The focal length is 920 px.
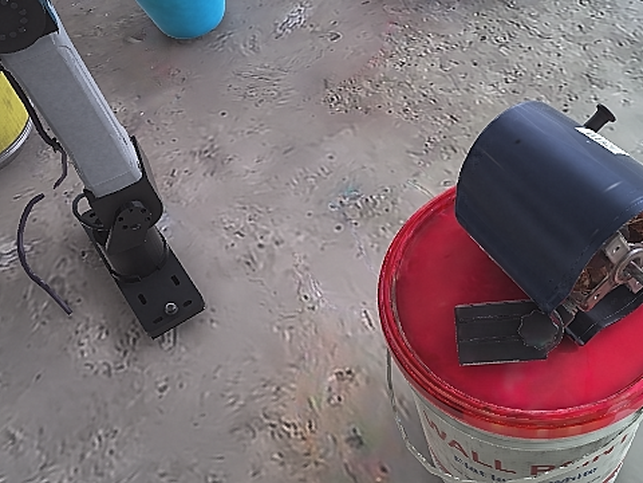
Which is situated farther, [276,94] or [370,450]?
[276,94]

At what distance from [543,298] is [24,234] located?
0.73 meters

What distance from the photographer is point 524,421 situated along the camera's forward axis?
1.997 ft

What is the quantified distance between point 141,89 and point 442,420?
2.413ft

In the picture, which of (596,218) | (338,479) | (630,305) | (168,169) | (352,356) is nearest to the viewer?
(596,218)

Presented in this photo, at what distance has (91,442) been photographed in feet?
3.06

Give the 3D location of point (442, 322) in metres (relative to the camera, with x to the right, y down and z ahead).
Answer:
(0.088, 0.059, 0.668)

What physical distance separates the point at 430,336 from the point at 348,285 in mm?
339

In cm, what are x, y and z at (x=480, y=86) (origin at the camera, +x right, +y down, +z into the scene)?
(19.8, -19.3, 114.8)

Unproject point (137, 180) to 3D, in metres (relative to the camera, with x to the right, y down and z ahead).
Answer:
(-0.179, -0.059, 0.909)

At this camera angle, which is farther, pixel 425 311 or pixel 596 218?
pixel 425 311

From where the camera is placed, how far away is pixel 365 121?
114.2 cm

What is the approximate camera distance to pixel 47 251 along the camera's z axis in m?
1.09

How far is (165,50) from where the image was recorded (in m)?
1.28

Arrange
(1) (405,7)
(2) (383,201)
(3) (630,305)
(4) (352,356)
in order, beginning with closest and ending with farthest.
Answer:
(3) (630,305) < (4) (352,356) < (2) (383,201) < (1) (405,7)

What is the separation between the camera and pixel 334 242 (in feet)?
3.40

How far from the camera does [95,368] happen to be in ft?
3.23

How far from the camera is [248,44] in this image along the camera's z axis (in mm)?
1261

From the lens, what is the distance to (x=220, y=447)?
0.91 metres

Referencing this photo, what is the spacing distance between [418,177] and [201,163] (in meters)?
0.27

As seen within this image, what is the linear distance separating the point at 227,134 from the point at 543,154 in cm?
62.0

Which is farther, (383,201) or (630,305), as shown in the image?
(383,201)

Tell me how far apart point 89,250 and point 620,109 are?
0.65 metres
